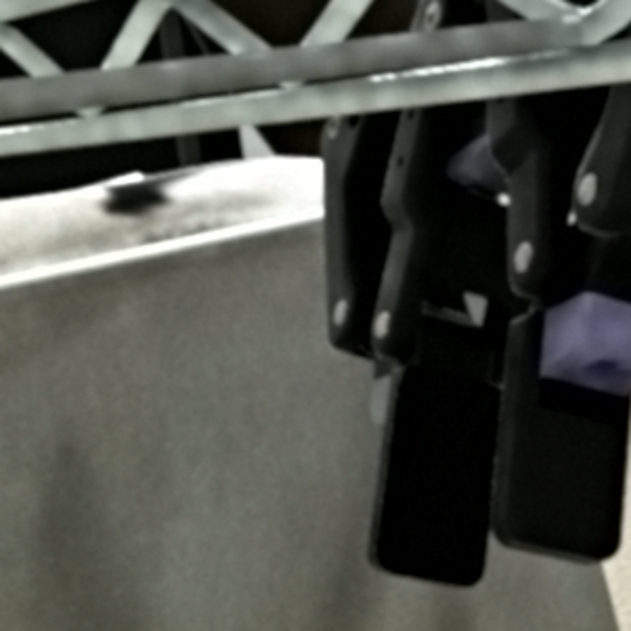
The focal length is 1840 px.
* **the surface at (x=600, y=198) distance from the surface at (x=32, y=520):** 1.2 m
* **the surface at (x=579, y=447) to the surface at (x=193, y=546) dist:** 1.2 m
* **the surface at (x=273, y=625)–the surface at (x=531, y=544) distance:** 1.3 m
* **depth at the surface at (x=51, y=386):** 1.4 m
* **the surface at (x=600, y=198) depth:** 0.3 m
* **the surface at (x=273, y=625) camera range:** 1.5 m
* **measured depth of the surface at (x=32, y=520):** 1.4 m
